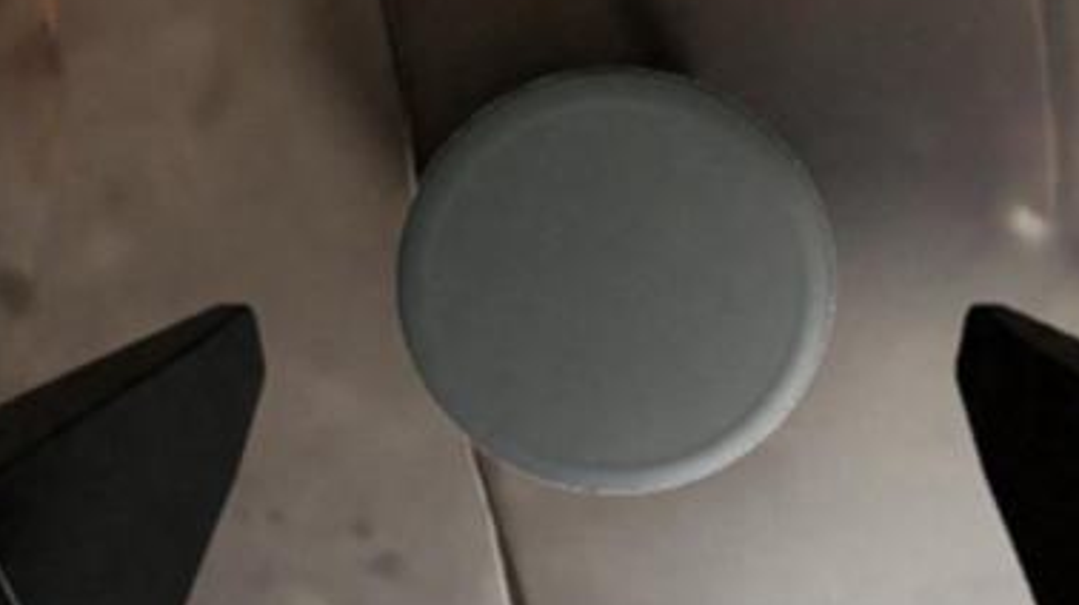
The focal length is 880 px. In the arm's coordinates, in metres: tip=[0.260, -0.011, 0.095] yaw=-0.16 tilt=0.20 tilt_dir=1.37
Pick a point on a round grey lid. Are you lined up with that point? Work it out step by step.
Round grey lid: at (583, 212)
Where the gripper would land: (609, 297)
Error right in the image ≈ -0.003 m
Error up in the image ≈ 0.013 m
Image right, in the arm's axes = (cos(yaw), sin(yaw)) = (cos(-0.16), sin(-0.16)) = (0.987, -0.159)
Image up, in the arm's axes = (-sin(yaw), cos(yaw)) = (0.159, 0.987)
Move = error right × image right + error up × image up = -0.003 × (0.987, -0.159) + 0.013 × (0.159, 0.987) = (-0.001, 0.013) m
New position = tip + move = (0.260, -0.011) + (-0.001, 0.013) = (0.259, 0.002) m
Distance to move = √((-0.001)² + 0.013²) = 0.013 m
Lined up (within 0.02 m)? 0.013 < 0.02, so yes
